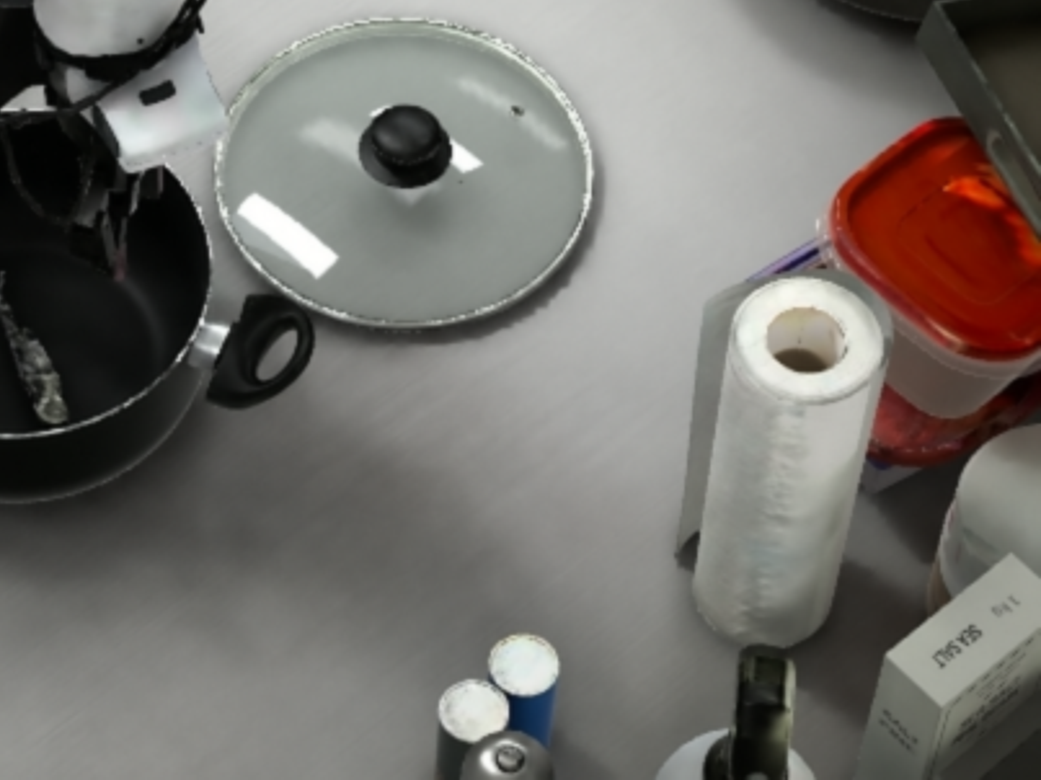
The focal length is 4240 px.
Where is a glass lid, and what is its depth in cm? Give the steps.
Position in the image: (489, 200)
Endpoints: (212, 175), (594, 175)
Size in the image = 594 - 212 = 382 px
True size ~ 24.6 cm
Depth = focal length * true size / size in the image = 4240 * 24.6 / 382 = 273.0 cm
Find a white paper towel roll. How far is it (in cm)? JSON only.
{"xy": [783, 548], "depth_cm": 244.9}
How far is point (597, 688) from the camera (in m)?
2.536
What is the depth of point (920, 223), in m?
2.485
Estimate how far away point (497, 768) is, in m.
2.264
